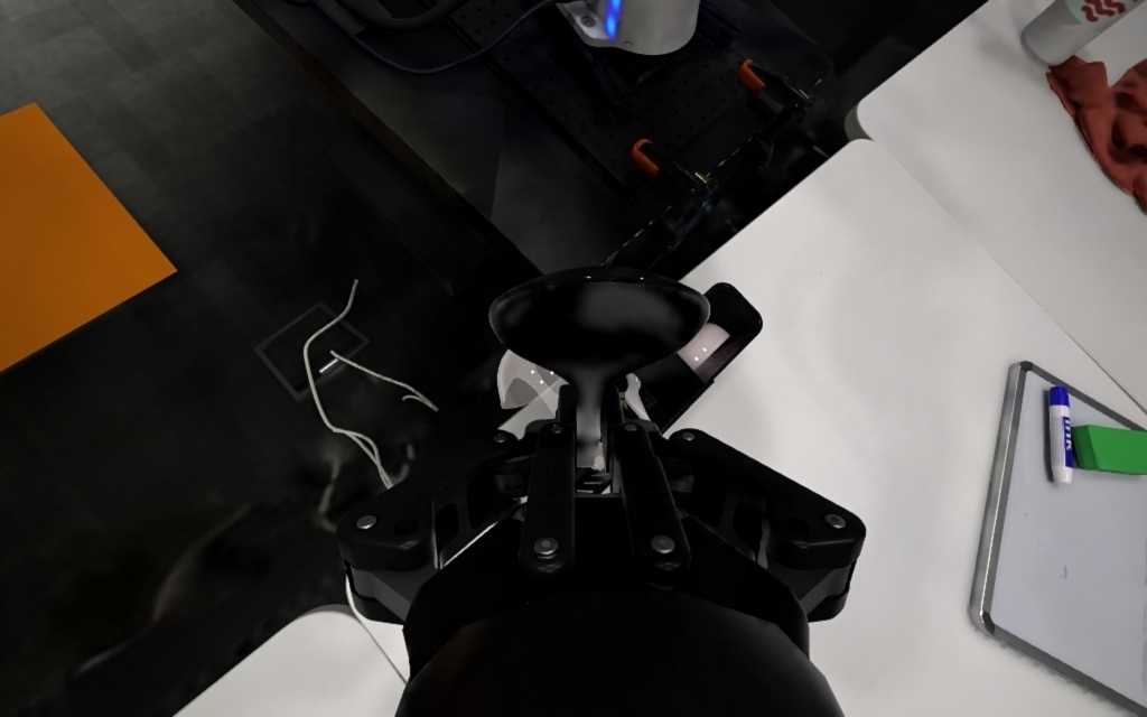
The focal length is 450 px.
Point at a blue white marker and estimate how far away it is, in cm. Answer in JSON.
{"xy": [1060, 422], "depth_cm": 57.3}
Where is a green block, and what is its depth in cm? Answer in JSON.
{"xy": [1099, 452], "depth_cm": 56.5}
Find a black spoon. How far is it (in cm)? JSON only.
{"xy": [642, 310], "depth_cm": 13.5}
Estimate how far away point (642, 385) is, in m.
0.496
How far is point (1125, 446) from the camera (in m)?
0.576
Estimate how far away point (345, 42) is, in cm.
50.7
